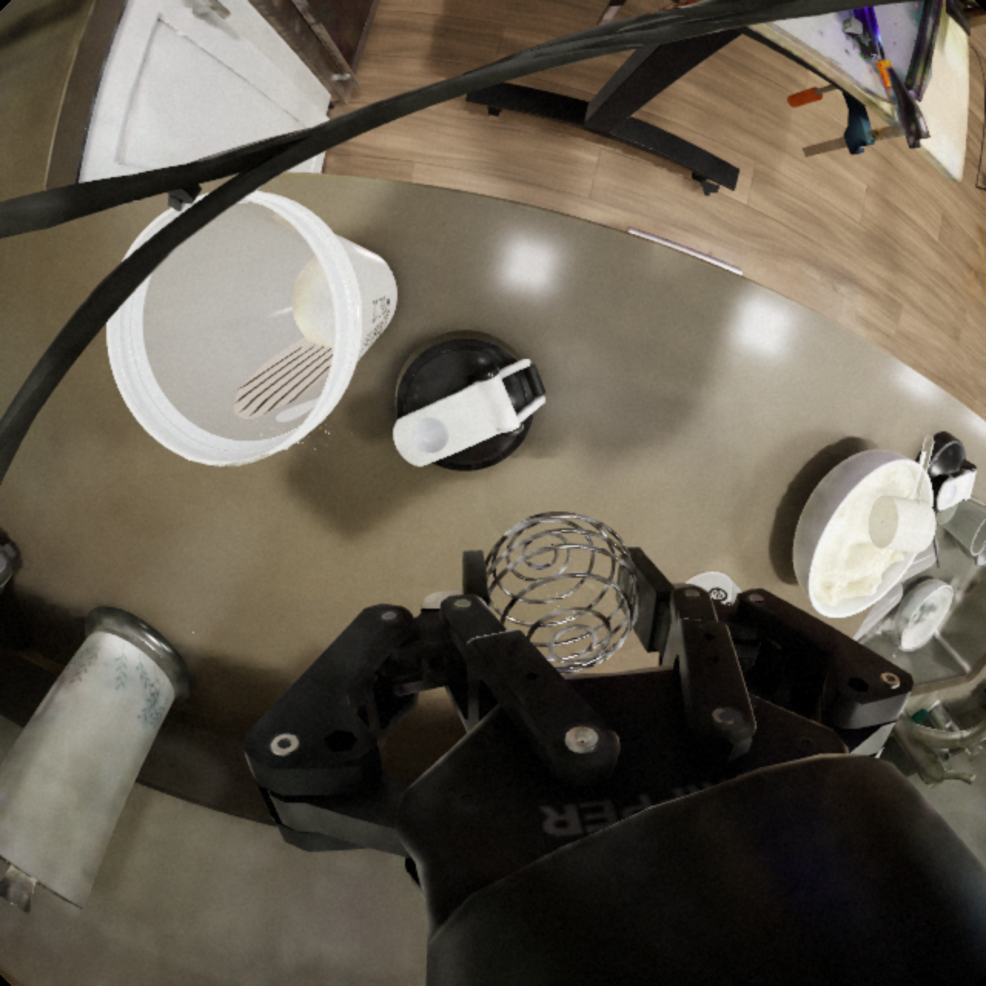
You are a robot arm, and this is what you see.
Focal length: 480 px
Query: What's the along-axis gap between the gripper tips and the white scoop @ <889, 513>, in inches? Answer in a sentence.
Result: The white scoop @ <889, 513> lies ahead of the gripper tips, along the gripper axis, by 4.1in.
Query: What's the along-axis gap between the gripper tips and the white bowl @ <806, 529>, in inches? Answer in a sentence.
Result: The white bowl @ <806, 529> lies ahead of the gripper tips, along the gripper axis, by 5.8in.
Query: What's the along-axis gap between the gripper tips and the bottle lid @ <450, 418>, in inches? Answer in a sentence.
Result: The bottle lid @ <450, 418> lies ahead of the gripper tips, along the gripper axis, by 5.1in.
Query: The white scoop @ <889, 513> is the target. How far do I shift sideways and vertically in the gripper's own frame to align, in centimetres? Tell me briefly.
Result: The gripper should go 30.8cm right and 2.1cm down.
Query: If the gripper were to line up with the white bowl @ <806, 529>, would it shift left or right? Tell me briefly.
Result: Measured against the claw, the white bowl @ <806, 529> lies right.
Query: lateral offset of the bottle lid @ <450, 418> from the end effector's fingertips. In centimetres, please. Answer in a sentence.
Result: Measured sideways from the fingers, the position of the bottle lid @ <450, 418> is 3.9cm left.
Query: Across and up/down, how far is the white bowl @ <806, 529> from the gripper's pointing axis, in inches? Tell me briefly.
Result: It's 9.8in right and 1.8in down.
